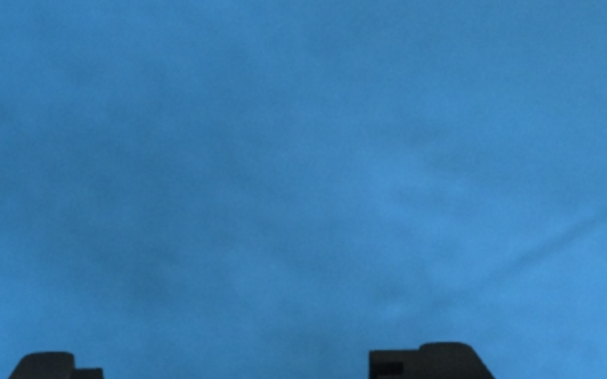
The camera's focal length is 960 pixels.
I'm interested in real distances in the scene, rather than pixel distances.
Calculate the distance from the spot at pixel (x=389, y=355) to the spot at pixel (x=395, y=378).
0.4cm
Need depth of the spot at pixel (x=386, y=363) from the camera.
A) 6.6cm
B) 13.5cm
A
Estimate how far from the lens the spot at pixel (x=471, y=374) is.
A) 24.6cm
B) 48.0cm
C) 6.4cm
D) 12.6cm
C
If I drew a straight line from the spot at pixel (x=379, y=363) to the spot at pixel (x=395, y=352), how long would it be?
0.2cm
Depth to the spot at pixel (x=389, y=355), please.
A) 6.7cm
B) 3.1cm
A
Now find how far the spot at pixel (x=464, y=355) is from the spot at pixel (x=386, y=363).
0.6cm
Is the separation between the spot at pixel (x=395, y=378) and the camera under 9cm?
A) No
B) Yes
B
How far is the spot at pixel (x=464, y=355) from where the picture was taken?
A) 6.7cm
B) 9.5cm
A
